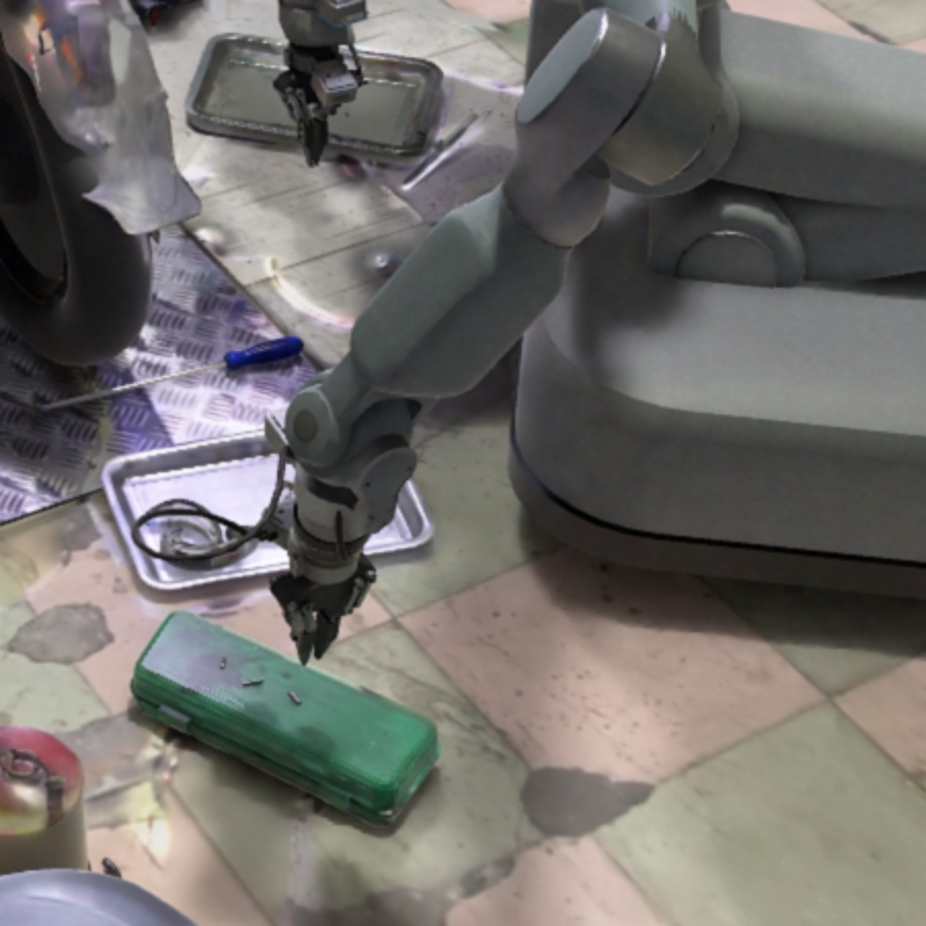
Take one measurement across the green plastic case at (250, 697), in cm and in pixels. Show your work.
Actual size ≈ 29.2 cm
Opposite edges: (146, 646), (422, 782)
Apparent size = √((422 - 146)² + (782 - 646)²) = 308 px
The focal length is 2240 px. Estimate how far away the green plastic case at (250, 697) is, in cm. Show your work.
Distance = focal length × actual size / apparent size = 2240 × 29.2 / 308 = 212.4 cm
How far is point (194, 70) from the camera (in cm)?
297.3
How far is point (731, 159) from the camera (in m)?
2.138
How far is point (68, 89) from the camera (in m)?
2.113
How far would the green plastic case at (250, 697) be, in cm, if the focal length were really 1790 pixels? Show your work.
Distance = focal length × actual size / apparent size = 1790 × 29.2 / 308 = 169.7 cm
